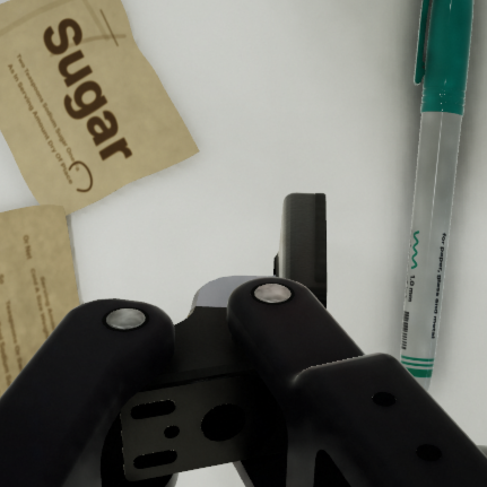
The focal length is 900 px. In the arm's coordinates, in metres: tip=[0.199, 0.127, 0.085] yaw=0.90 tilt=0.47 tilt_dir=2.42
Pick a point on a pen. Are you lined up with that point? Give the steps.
Pen: pixel (431, 218)
Where the gripper would land: (401, 237)
Gap right in the picture ≈ 0.006 m
Gap up in the picture ≈ 0.006 m
Picture right, in the arm's axes = (cos(yaw), sin(yaw)) = (cos(0.90), sin(0.90)) = (0.622, 0.783)
Picture up, in the arm's axes = (-sin(yaw), cos(yaw)) = (-0.783, 0.622)
Move = gap right × picture right + gap up × picture up = 0.006 × (0.622, 0.783) + 0.006 × (-0.783, 0.622) = (-0.001, 0.008) m
Goal = tip + move = (0.199, 0.127) + (-0.001, 0.008) = (0.198, 0.135) m
Distance to move = √((-0.001)² + 0.008²) = 0.008 m
Lined up (within 0.02 m)? 0.008 < 0.02, so yes
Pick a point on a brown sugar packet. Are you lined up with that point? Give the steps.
Brown sugar packet: pixel (38, 69)
Where the gripper would land: (401, 237)
Gap right in the picture ≈ -0.108 m
Gap up in the picture ≈ 0.043 m
Picture right, in the arm's axes = (cos(yaw), sin(yaw)) = (cos(0.90), sin(0.90)) = (0.622, 0.783)
Picture up, in the arm's axes = (-sin(yaw), cos(yaw)) = (-0.783, 0.622)
Move = gap right × picture right + gap up × picture up = -0.108 × (0.622, 0.783) + 0.043 × (-0.783, 0.622) = (-0.101, -0.058) m
Goal = tip + move = (0.199, 0.127) + (-0.101, -0.058) = (0.098, 0.069) m
Distance to move = √((-0.101)² + (-0.058)²) = 0.116 m
Lined up (within 0.02 m)? 0.116 ≥ 0.02, so no
